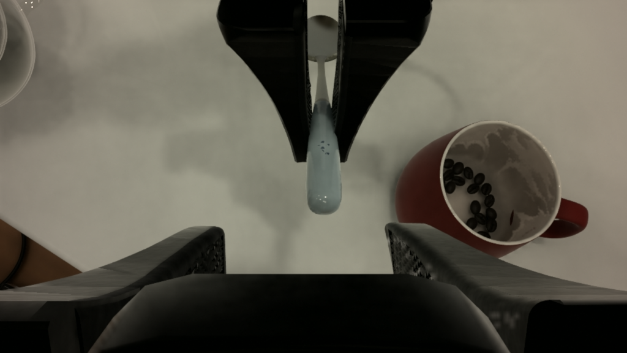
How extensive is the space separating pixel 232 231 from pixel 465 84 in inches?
8.93

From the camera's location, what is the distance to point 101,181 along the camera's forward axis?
35.9 cm

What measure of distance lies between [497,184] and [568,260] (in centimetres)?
8.5

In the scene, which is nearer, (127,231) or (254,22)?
(254,22)

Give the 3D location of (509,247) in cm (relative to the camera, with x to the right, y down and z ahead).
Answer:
(11.7, 4.2, 30.0)

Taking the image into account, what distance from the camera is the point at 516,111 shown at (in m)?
0.421

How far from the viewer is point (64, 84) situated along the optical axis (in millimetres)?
373

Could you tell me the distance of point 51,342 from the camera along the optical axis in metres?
0.044

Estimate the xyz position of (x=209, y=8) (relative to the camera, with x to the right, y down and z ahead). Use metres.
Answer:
(-0.084, -0.135, 0.405)

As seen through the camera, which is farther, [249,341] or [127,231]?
[127,231]

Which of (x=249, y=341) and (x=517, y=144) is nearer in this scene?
(x=249, y=341)

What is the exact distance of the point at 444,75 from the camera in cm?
42.0

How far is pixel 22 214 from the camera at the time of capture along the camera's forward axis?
0.346 metres

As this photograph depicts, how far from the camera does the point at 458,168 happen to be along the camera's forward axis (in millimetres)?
384

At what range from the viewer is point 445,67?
422mm

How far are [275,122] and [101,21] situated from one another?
156 mm

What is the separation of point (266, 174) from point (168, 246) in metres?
0.285
